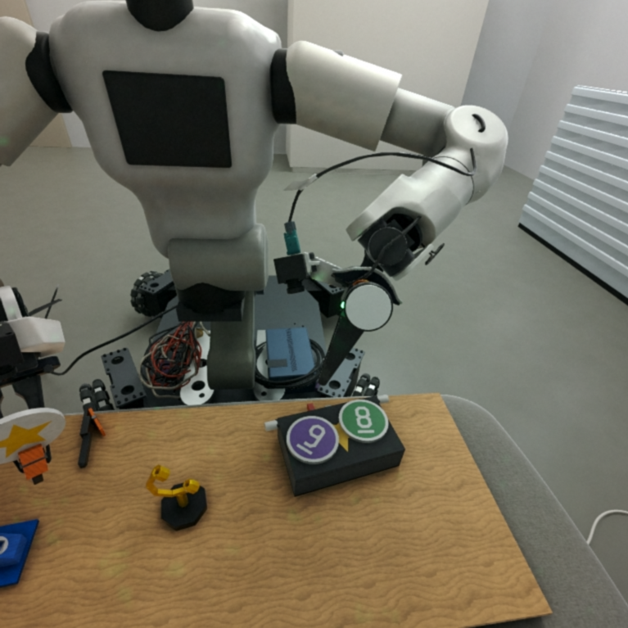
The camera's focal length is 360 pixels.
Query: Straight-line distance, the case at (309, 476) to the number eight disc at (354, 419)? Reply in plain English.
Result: A straight line from the case at (309, 476) to the number eight disc at (354, 419) would be 91 mm long.
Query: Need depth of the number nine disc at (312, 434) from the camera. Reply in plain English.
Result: The depth at the number nine disc at (312, 434) is 429 mm.
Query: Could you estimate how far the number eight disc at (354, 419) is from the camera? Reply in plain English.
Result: The number eight disc at (354, 419) has a depth from the camera of 449 mm.
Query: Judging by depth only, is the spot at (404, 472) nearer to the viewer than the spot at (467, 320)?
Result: Yes.
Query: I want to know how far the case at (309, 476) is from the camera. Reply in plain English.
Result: The case at (309, 476) appears at a camera distance of 392 mm.
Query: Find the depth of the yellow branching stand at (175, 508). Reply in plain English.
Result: Measured from the camera, the yellow branching stand at (175, 508) is 383 mm away.
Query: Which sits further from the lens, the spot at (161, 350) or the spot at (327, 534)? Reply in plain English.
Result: Checking the spot at (327, 534) against the spot at (161, 350), the farther from the camera turns out to be the spot at (161, 350).
